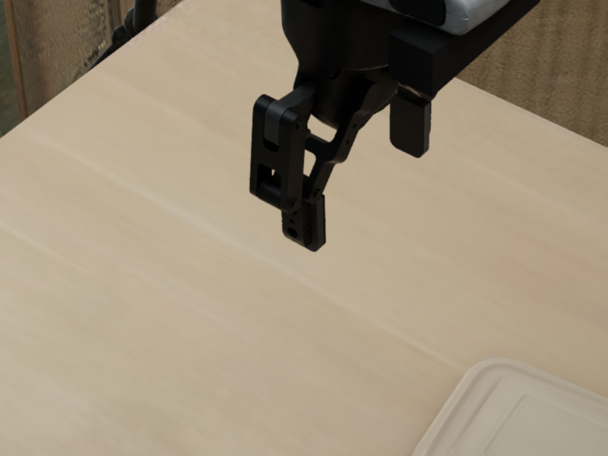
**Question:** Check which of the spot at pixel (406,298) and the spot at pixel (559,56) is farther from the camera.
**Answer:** the spot at pixel (559,56)

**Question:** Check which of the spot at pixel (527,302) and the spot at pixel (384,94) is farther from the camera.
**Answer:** the spot at pixel (527,302)

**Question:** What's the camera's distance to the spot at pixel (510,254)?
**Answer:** about 1.41 metres

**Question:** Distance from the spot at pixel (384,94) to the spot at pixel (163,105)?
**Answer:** about 0.59 metres

